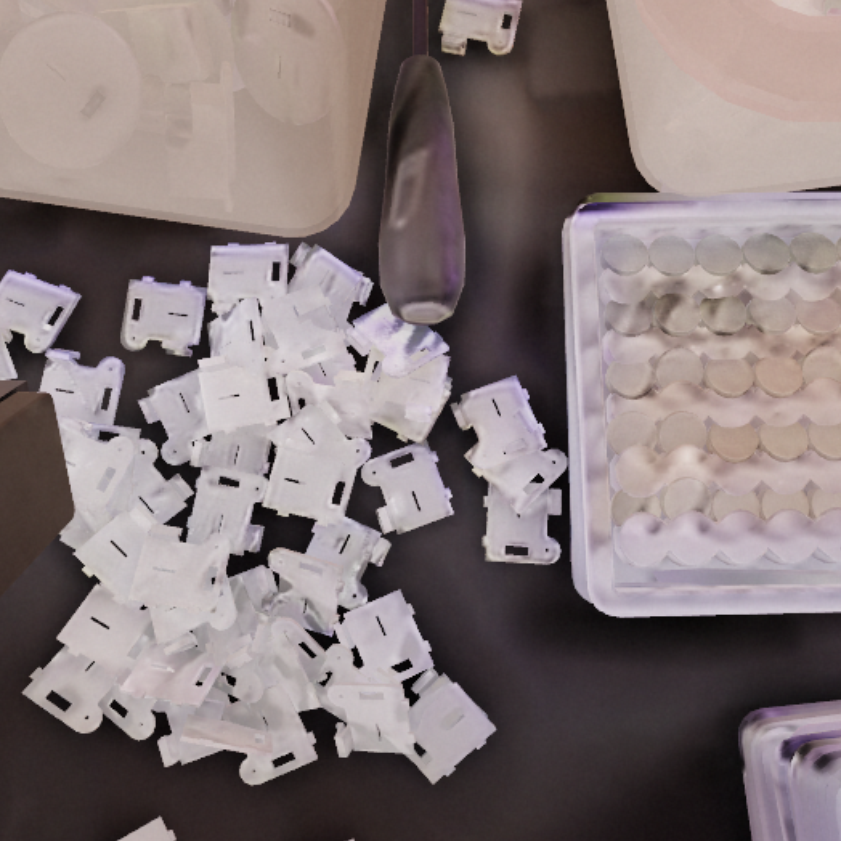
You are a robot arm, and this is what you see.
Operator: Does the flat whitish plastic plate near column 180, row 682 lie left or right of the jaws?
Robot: left
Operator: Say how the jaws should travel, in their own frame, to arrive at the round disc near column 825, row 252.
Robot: right 89 mm, then up 0 mm, then forward 119 mm
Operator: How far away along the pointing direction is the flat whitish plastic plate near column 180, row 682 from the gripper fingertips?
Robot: about 66 mm
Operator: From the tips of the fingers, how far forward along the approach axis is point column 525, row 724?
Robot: about 72 mm
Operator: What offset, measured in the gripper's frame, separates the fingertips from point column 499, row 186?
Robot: right 11 mm, then up 13 mm, then forward 140 mm
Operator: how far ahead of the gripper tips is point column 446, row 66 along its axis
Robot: about 156 mm
